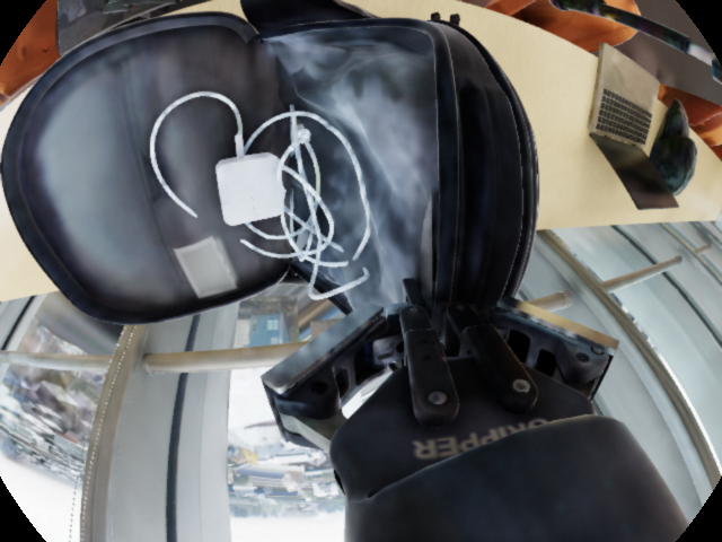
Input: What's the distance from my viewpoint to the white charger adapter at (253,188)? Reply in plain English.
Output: The z-distance from the camera to the white charger adapter at (253,188) is 8.7 inches.
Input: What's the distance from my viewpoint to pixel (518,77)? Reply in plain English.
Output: The z-distance from the camera to pixel (518,77) is 14.8 inches.
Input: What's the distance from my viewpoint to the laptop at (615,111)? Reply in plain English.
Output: The z-distance from the camera to the laptop at (615,111) is 16.3 inches.
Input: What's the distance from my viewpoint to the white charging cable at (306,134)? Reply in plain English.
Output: The z-distance from the camera to the white charging cable at (306,134) is 7.7 inches.
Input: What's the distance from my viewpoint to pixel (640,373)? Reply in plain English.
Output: The z-distance from the camera to pixel (640,373) is 13.3 inches.
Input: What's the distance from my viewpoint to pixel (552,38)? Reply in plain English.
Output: The z-distance from the camera to pixel (552,38) is 12.7 inches.
